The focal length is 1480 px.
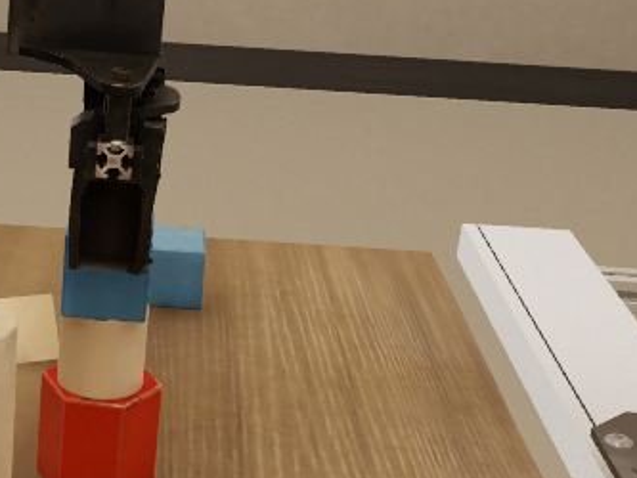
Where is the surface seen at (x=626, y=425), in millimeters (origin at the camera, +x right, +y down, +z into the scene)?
(123, 76, 626)

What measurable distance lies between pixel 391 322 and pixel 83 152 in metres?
0.282

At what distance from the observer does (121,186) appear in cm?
43.7

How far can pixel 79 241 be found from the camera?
44.2 cm

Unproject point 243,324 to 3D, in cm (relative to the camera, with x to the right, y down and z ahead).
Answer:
(-3.3, 3.8, 65.8)

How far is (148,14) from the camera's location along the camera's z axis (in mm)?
439

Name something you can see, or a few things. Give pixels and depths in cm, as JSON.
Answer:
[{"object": "short wooden cylinder", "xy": [83, 341], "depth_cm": 47.7}, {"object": "red hexagonal block", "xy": [111, 434], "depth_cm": 48.6}]

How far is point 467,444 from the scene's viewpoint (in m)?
0.577

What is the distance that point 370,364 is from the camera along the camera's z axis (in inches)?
24.98

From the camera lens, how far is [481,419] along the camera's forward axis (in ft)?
1.963

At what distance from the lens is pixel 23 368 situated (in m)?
0.590

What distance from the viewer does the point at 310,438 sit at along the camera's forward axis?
56.4 cm
